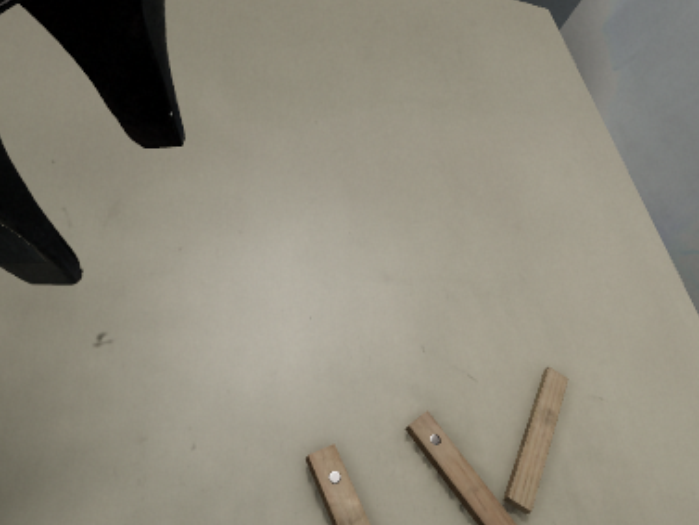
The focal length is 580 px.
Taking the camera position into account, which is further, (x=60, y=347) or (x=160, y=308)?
(x=160, y=308)

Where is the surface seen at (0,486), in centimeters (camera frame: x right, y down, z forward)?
(-16.2, 10.8, 29.8)

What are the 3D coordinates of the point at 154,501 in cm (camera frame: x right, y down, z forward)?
(-9.5, 12.3, 30.9)

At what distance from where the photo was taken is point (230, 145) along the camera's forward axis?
470mm

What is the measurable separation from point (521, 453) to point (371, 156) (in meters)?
0.27

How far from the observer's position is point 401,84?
0.58 meters

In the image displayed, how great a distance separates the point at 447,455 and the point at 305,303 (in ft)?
0.45

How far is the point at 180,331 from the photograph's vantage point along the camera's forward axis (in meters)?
0.37

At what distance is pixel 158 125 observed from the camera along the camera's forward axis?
253 mm

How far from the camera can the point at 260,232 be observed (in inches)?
16.84

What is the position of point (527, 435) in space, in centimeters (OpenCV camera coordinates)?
(12.5, 11.7, 38.0)

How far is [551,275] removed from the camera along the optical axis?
485 mm

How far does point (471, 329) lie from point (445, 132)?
0.22m

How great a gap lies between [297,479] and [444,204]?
0.868 ft

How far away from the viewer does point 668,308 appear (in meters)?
0.50

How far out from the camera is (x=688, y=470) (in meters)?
0.41

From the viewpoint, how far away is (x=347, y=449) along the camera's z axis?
0.35m

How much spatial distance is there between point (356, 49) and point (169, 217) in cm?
29.1

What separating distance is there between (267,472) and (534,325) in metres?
0.24
